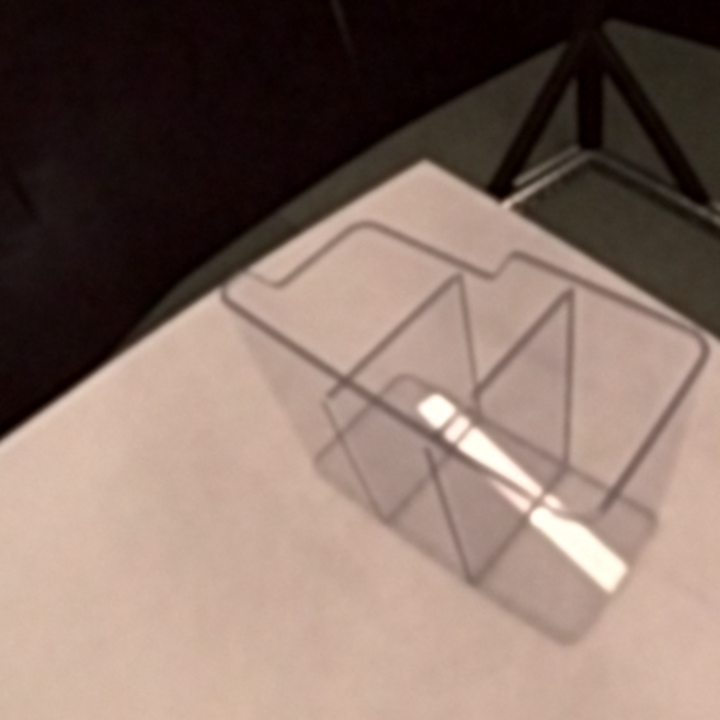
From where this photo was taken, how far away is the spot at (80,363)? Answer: 1.35m
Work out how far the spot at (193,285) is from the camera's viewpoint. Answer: 1.51m
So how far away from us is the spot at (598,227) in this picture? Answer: 1.32m
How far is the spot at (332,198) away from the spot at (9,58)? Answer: 0.84m
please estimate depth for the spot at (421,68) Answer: 1.68m
